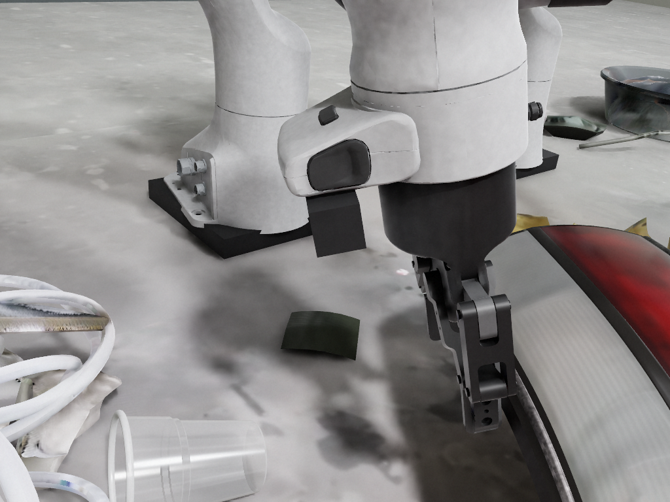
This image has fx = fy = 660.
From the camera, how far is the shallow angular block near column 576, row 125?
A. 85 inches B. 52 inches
B
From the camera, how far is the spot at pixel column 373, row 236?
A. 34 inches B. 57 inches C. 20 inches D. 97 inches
A
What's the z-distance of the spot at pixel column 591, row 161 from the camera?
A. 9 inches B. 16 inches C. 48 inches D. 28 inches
C
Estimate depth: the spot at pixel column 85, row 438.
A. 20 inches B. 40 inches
A
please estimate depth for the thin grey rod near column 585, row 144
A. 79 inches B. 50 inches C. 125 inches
B
